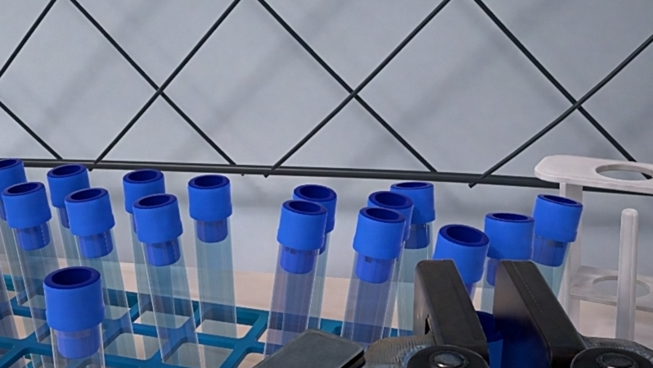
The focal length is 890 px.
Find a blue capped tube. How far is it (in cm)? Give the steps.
Pixel: (203, 204)
Opposite edges: (208, 174), (218, 335)
Apparent size = √((218 - 208)² + (335 - 174)²) = 161 px
Actual size ≈ 5.2 cm
Distance from the camera = focal length · actual size / apparent size = 890 · 5.2 / 161 = 28.7 cm
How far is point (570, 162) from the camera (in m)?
0.335
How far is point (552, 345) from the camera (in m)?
0.133
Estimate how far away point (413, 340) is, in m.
0.140
